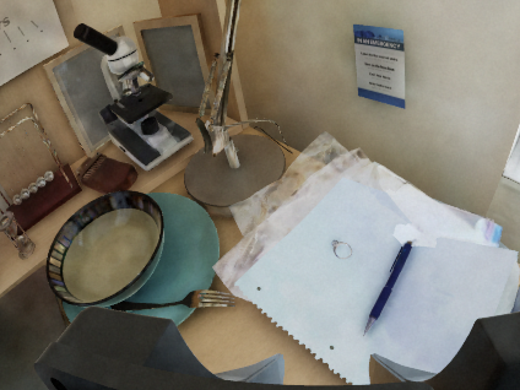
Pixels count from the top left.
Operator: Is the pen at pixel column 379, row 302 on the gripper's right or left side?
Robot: right
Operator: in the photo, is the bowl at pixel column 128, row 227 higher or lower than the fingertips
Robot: higher
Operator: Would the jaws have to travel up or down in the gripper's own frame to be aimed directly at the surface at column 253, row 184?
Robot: down
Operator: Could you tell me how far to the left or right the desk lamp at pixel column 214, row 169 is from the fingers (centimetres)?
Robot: 18.4 left
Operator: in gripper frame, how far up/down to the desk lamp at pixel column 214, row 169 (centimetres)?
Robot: 4.5 down
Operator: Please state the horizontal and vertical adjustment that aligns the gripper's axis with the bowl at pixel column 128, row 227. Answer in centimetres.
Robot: 30.1 left, 10.4 down
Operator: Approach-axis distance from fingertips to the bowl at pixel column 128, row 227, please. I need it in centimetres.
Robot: 29.2
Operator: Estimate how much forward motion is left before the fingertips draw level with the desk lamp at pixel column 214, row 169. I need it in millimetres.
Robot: 401
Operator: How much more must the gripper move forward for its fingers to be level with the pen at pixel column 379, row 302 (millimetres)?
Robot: 176
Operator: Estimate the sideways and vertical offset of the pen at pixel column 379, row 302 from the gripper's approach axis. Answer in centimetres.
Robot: 6.1 right, 11.7 down
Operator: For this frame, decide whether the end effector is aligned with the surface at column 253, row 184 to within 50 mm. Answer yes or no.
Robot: no
